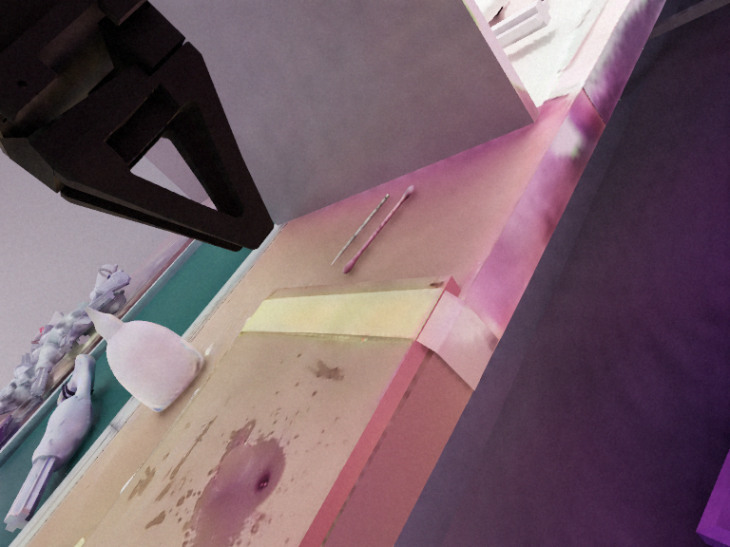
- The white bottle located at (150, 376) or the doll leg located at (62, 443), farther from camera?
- The doll leg
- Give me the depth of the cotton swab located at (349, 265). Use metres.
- ~0.293 meters
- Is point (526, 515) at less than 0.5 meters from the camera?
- No
